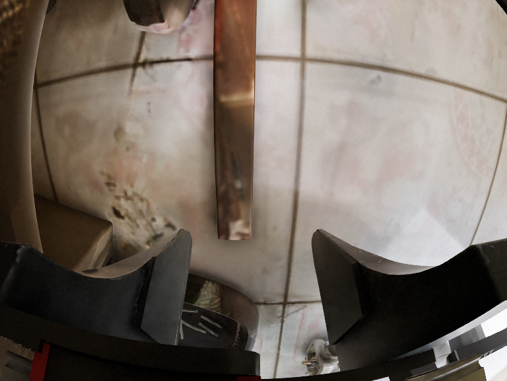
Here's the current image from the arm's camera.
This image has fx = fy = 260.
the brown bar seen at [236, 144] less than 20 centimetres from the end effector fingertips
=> Yep
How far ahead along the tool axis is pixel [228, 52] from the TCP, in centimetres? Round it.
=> Approximately 14 centimetres
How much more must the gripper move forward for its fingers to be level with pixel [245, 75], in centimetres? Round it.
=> Approximately 13 centimetres
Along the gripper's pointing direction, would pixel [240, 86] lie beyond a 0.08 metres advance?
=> Yep
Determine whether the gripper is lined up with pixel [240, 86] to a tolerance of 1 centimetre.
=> Nope
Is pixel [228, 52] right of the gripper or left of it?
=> Left
